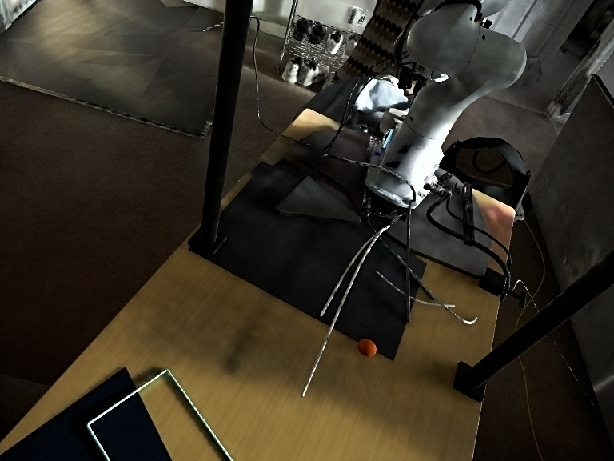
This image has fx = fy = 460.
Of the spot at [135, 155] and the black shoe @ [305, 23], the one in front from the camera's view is the spot at [135, 155].
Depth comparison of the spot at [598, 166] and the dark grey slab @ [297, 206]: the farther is the spot at [598, 166].
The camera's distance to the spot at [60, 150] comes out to 2.0 metres.
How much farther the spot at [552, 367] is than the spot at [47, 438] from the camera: 1.3 metres.
